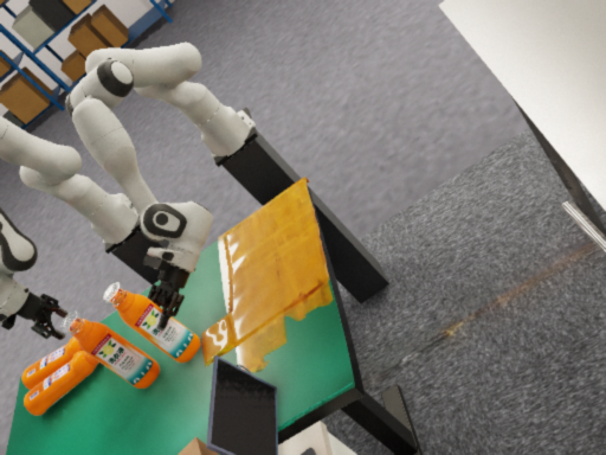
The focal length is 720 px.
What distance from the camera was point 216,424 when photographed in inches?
60.76

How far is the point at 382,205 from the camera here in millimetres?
3183

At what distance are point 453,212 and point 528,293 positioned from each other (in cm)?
55.7

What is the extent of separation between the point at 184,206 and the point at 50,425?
835mm

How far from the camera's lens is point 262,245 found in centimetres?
209.2

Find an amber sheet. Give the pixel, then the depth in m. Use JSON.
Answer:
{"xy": [278, 241], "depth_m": 2.057}

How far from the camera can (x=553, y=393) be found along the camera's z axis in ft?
7.05

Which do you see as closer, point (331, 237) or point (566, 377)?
point (566, 377)

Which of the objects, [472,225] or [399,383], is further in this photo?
[472,225]

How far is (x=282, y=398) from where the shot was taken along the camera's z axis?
65.53 inches

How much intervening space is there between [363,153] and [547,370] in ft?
5.24

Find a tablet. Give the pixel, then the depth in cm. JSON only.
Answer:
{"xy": [250, 410], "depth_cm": 160.7}

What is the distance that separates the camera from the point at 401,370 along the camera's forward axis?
2.55m

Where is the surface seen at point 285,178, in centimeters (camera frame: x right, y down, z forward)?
(-5.9, -16.8, 247.8)

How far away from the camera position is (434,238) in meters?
2.86

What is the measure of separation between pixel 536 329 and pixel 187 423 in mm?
1166

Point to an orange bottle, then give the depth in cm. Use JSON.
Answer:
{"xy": [130, 364], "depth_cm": 194.9}

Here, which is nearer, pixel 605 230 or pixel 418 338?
pixel 605 230

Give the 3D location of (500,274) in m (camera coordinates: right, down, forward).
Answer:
(0.694, 0.165, 2.550)

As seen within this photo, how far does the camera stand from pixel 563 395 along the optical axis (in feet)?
6.98
